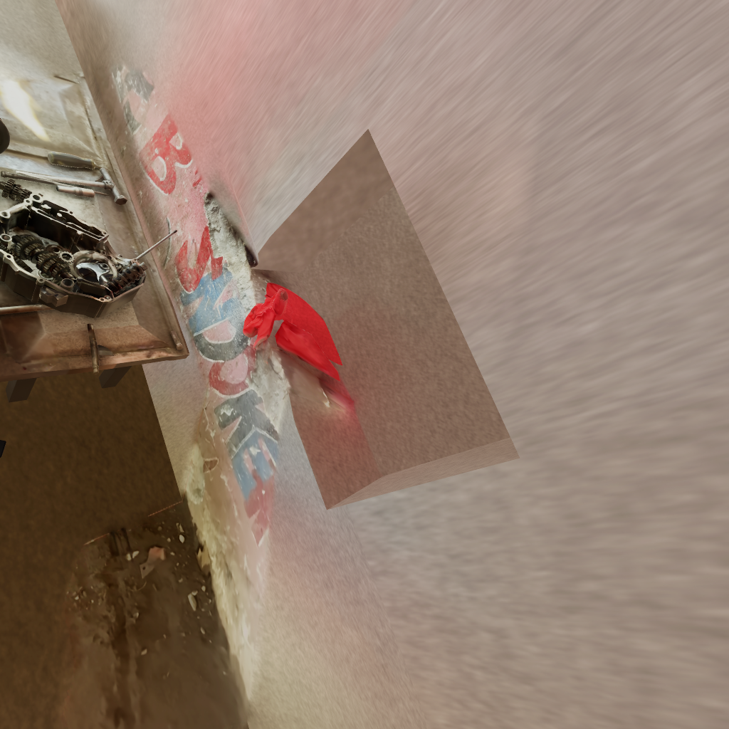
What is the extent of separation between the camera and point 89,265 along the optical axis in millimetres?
970

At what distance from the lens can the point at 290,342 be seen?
1108 millimetres

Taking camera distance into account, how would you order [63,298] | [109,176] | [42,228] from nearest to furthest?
[63,298]
[42,228]
[109,176]

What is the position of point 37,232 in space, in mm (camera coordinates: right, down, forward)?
(-806, -325, 952)

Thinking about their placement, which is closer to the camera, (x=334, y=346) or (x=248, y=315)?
(x=248, y=315)

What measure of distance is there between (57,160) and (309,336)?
0.860 m

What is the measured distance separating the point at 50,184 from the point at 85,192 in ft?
0.255

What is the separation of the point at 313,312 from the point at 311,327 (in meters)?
0.065

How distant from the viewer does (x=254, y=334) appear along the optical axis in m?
1.085

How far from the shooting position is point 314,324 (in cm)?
122.8

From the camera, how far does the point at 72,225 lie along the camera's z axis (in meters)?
0.959

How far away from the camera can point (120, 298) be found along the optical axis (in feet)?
3.254

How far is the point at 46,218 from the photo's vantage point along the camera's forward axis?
920 mm

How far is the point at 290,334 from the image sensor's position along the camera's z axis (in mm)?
1106

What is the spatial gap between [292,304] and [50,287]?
0.584 m

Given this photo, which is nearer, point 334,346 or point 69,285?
point 69,285

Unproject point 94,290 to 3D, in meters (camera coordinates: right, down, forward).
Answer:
(-0.672, -0.183, 0.962)
